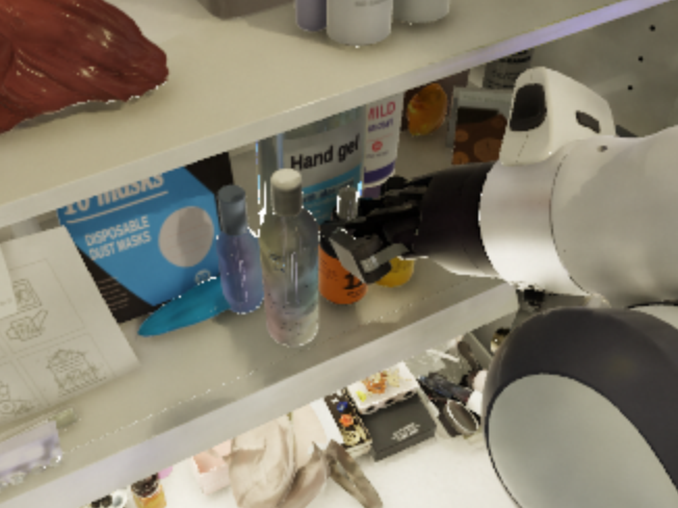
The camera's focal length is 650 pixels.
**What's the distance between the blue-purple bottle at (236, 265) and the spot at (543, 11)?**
308 mm

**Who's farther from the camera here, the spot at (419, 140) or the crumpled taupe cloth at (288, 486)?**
The crumpled taupe cloth at (288, 486)

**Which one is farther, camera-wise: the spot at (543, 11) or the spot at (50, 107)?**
The spot at (543, 11)

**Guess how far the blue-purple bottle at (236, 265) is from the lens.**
553 mm

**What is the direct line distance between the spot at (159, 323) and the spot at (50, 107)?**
260 mm

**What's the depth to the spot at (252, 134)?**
400 mm

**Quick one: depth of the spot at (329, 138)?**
536 mm

